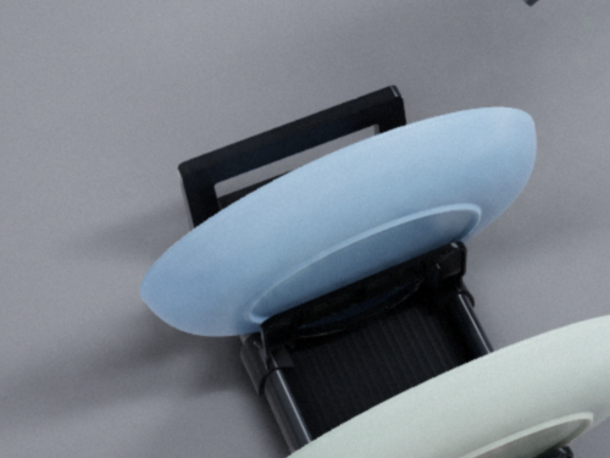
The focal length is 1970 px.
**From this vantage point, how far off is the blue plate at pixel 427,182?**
82.9 cm

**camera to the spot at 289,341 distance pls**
94.5 cm

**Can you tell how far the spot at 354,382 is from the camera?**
97.4 cm

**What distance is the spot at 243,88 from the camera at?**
107.8 cm

